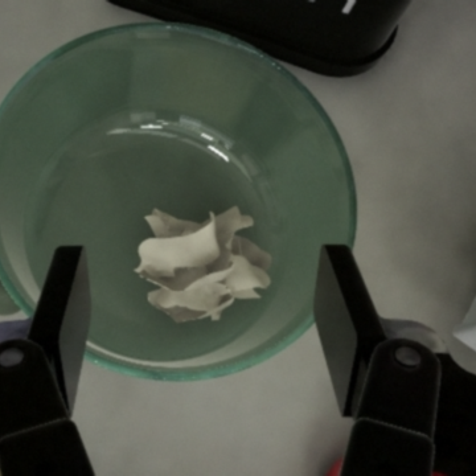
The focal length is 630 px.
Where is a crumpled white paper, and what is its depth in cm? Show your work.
Pixel: (192, 250)
Opposite edges: (200, 223), (204, 317)
Span in the image = √((204 − 200)² + (317 − 223)²) = 94 px
Physical span ≈ 4.0 cm
Depth = focal length × physical span ÷ span in the image = 630 × 4.0 ÷ 94 = 26.8 cm
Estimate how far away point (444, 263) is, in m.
0.328
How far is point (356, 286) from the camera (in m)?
0.135
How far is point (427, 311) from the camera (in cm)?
31.8
